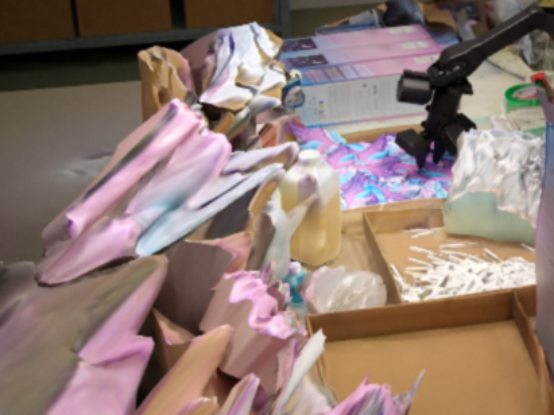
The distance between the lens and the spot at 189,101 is 2.56 metres.
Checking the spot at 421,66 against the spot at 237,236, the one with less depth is the spot at 237,236.
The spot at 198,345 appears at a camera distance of 2.04 metres.
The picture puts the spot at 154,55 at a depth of 2.45 metres.
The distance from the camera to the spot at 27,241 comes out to 2.73 metres.
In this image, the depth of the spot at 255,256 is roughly 2.40 metres.
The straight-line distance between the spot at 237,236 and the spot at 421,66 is 1.14 metres.
